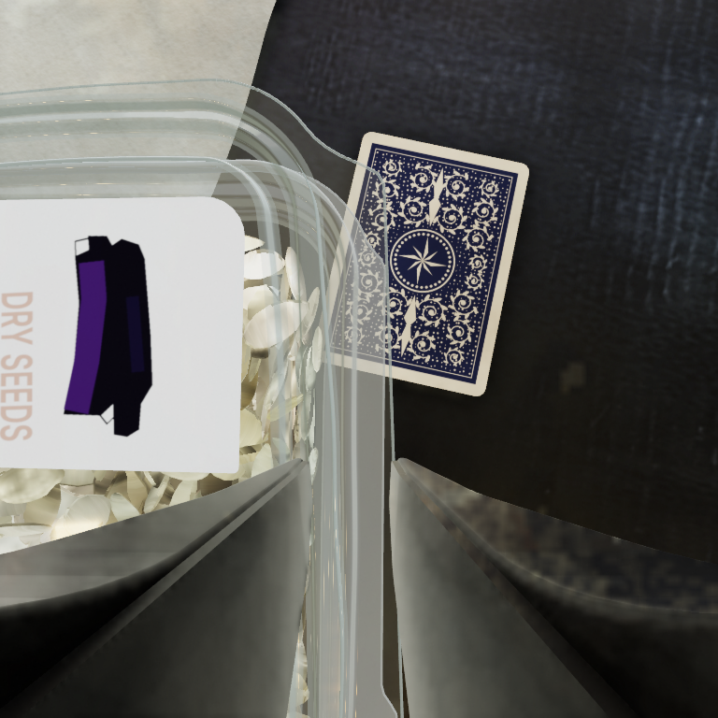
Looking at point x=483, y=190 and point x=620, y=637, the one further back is point x=483, y=190.
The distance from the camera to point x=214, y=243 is 10.6 centimetres.
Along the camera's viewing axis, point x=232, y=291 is 10.5 centimetres out.
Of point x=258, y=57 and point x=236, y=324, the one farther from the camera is point x=258, y=57.
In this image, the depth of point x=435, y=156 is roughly 21.1 centimetres.
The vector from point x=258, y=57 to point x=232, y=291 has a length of 15.1 centimetres.
